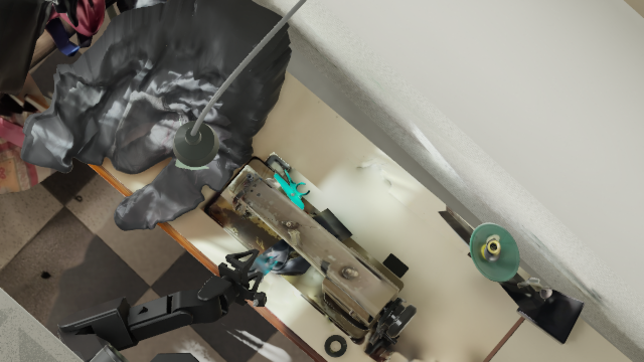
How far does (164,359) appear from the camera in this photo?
16.734ft

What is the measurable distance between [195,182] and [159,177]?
0.09m

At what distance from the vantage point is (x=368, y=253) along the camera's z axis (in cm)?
458.5

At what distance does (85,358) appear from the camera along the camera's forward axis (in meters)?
4.19

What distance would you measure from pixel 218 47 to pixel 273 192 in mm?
421

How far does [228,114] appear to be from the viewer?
179.64 inches

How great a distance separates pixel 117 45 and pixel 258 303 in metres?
0.73

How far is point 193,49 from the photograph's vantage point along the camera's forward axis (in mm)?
4583

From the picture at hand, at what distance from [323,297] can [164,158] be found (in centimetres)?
51.4

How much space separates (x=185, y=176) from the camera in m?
4.61

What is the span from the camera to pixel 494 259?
14.579ft

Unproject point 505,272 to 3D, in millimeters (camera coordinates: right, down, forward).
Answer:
(434, 215, 4485)

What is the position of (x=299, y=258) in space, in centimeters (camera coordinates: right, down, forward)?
(-5.5, 18.8, 457.3)

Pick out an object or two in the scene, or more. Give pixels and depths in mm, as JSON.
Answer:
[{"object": "black sewing machine handwheel", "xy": [395, 324], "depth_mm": 4339}, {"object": "beige sewing machine", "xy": [265, 227], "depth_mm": 4599}, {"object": "navy blue strap", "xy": [59, 32], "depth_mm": 4672}, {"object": "dark metal bracket", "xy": [524, 302], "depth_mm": 4499}, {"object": "teal thread snips", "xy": [278, 176], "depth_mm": 4612}, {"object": "black thread cone", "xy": [494, 254], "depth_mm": 4388}]

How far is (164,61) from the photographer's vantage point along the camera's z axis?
15.037ft
